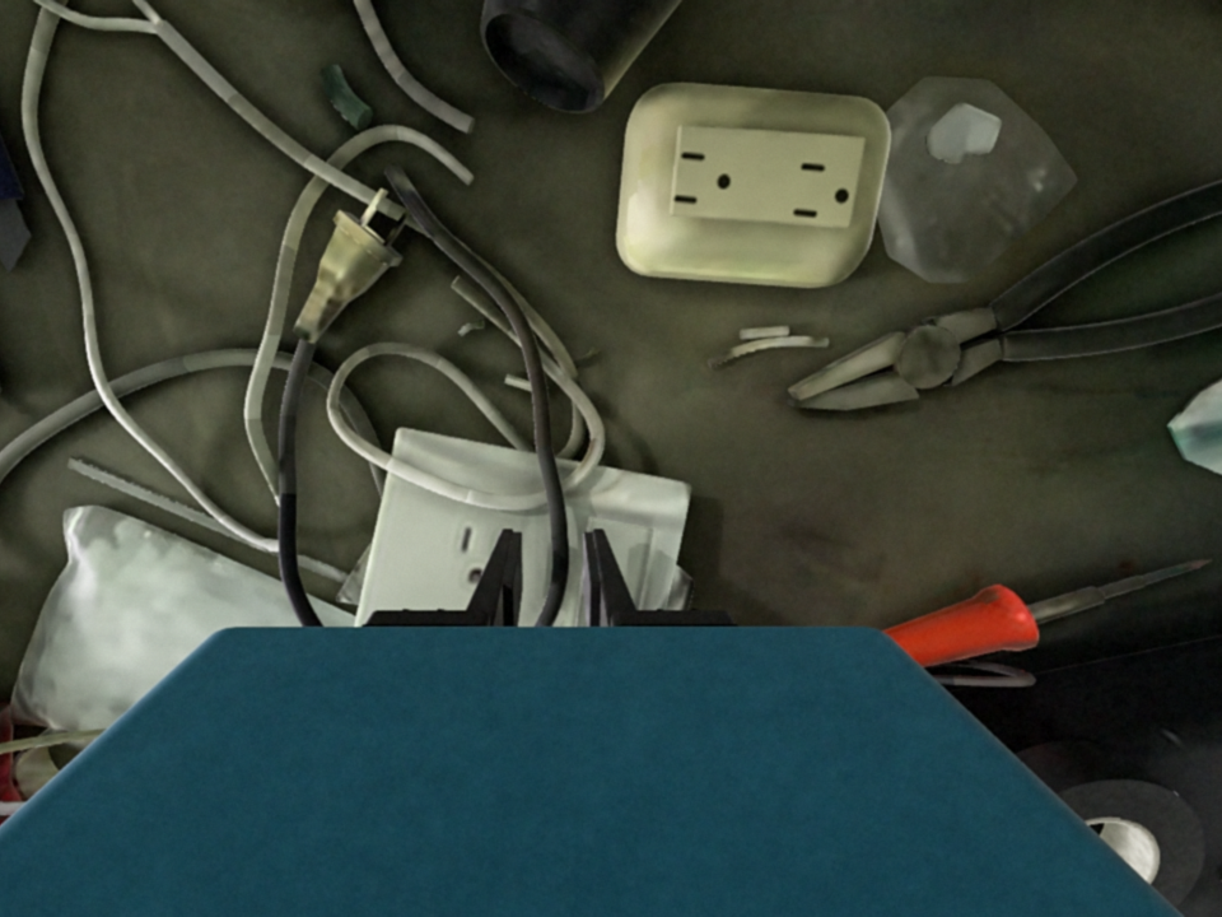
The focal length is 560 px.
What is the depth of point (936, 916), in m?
0.06
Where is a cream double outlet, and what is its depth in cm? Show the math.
Position in the image: (699, 177)
Opposite edges: (622, 175), (880, 196)
Apparent size = sqrt((880 - 622)**2 + (196 - 175)**2) = 259 px
Actual size ~ 9.0 cm
Depth = focal length * actual size / apparent size = 560 * 9.0 / 259 = 19.5 cm
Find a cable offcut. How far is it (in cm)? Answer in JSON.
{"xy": [345, 97], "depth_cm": 20.7}
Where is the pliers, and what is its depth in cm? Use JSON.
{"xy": [933, 362], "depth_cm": 22.7}
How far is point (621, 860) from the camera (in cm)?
6.4
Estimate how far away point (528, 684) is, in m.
0.09
